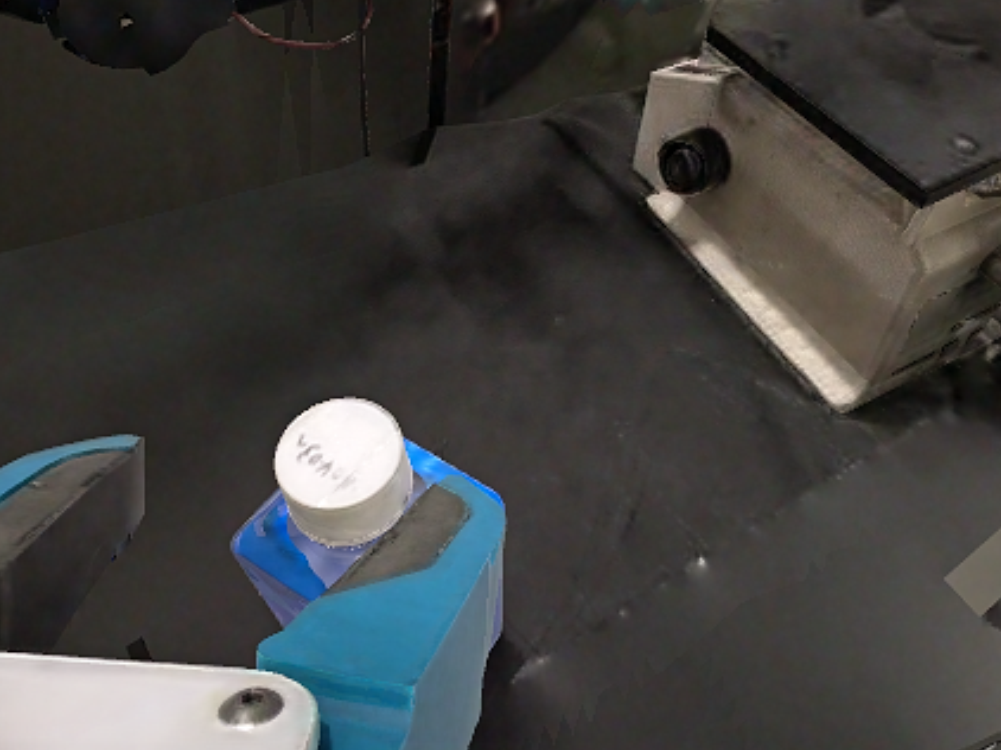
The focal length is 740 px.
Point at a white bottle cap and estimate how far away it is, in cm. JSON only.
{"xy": [349, 452], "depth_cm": 22.5}
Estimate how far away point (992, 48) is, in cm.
40.1
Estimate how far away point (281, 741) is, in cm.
8.5
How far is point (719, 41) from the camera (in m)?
0.411
